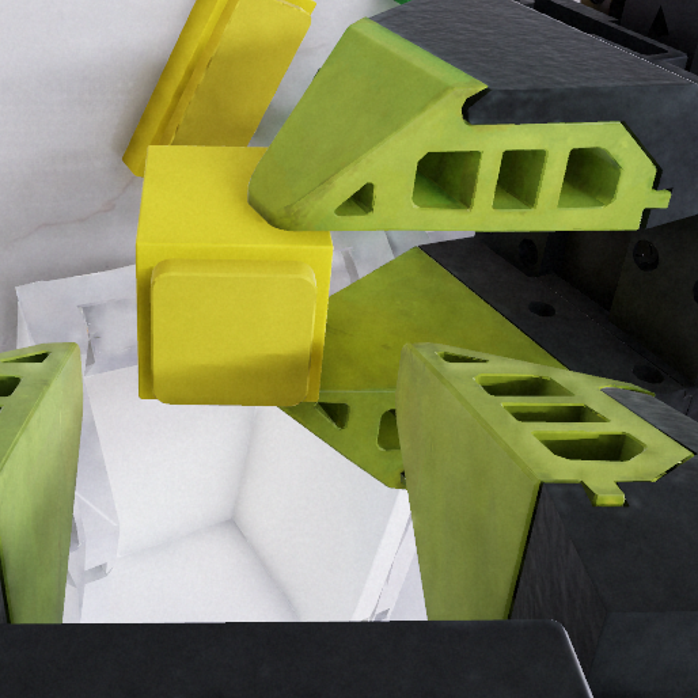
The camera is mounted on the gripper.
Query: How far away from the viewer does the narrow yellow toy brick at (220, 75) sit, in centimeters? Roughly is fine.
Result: about 27 cm
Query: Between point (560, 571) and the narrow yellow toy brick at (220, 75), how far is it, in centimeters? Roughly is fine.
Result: about 20 cm
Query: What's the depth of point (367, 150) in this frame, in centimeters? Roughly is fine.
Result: about 16 cm
